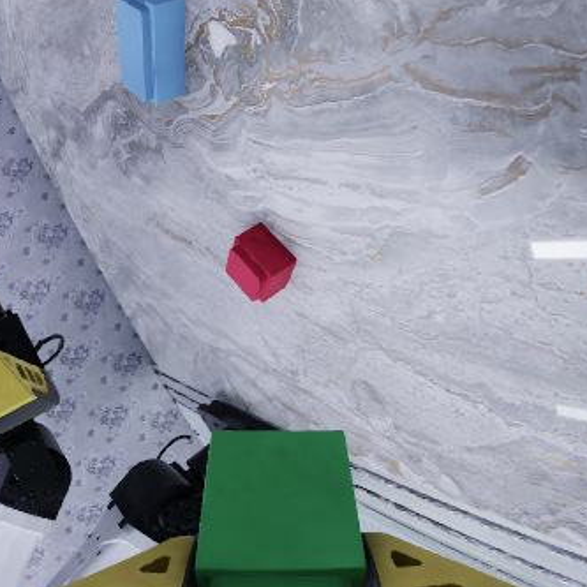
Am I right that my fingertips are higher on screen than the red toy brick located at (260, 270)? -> No.
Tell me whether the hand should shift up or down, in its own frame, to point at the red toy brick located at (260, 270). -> Down.
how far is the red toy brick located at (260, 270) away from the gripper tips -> Roughly 0.183 metres.
